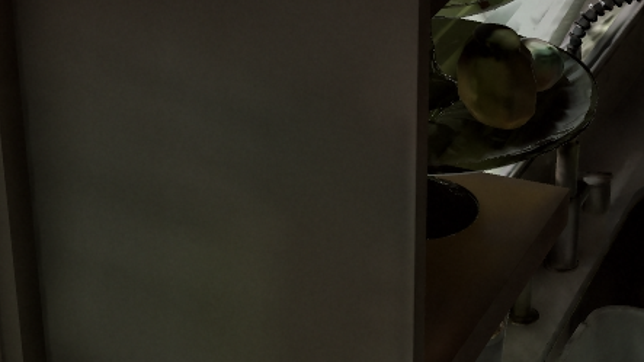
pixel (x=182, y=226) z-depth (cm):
139
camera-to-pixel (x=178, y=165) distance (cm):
136
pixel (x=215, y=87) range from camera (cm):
132
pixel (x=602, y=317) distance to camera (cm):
258
